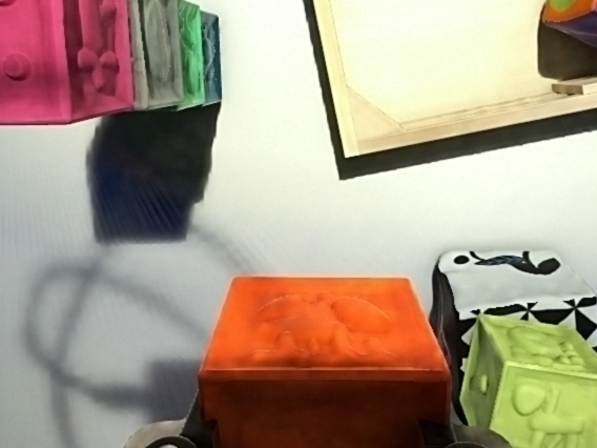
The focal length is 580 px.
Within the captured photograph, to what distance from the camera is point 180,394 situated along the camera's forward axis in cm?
44.0

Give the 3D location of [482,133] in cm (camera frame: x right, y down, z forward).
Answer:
(12.2, -6.0, 37.2)

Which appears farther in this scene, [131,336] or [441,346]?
[131,336]

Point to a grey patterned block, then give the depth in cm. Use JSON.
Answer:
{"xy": [164, 79], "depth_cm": 24.7}

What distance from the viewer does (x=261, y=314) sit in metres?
0.155

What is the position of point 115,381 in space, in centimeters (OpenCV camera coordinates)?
(-13.4, 11.5, 44.1)

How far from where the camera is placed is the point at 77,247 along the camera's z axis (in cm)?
41.6

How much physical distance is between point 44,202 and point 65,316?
84 millimetres

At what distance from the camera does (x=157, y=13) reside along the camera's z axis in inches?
9.14

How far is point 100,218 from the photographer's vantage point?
1.341ft

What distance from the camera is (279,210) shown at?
1.303ft

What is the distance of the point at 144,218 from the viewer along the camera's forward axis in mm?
406

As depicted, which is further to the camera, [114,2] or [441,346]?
[441,346]

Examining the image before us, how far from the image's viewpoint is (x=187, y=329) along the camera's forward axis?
0.426 meters

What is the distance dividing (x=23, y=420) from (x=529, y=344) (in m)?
0.372

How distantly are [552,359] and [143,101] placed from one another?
224mm

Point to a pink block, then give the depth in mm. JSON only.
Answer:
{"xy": [29, 13], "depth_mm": 167}

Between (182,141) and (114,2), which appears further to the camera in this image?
(182,141)

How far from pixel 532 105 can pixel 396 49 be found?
9.3 centimetres
